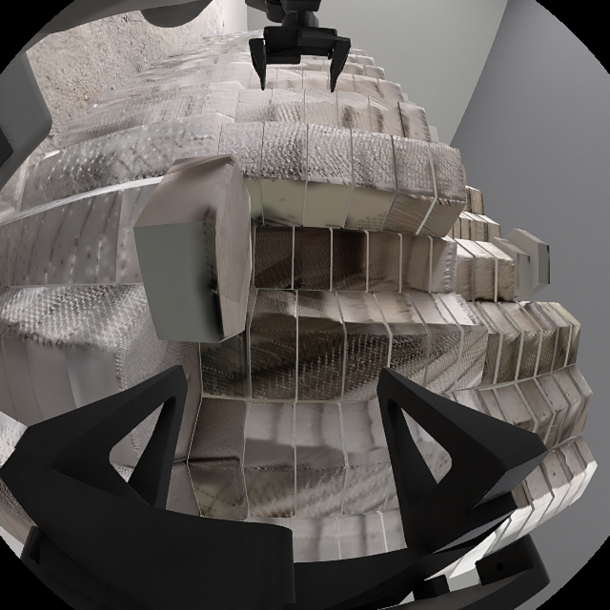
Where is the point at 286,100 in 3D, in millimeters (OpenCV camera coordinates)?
(-41, -449, 456)

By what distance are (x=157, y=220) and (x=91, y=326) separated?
4.84 inches

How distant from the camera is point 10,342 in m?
0.16

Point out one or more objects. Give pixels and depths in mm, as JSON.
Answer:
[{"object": "grey hexagonal block", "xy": [176, 219], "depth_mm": 185}, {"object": "stacked paver", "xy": [364, 199], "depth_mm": 414}]

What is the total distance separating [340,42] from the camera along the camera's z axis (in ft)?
0.73

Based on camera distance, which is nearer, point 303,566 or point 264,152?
point 303,566

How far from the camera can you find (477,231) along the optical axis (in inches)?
32.17

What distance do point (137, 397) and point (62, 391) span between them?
0.710 feet

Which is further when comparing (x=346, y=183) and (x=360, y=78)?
(x=360, y=78)

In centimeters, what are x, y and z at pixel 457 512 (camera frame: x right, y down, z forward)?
(4.2, 5.7, 4.8)

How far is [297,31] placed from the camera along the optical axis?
0.22 meters

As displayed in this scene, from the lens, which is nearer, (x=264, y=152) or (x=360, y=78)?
(x=264, y=152)

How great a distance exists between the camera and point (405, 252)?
1.621 feet

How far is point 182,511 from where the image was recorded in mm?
236

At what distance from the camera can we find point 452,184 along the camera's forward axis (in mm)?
390

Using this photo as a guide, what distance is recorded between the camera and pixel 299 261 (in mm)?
482

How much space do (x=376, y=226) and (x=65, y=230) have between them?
52.1 cm

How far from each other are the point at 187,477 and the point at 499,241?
903 mm
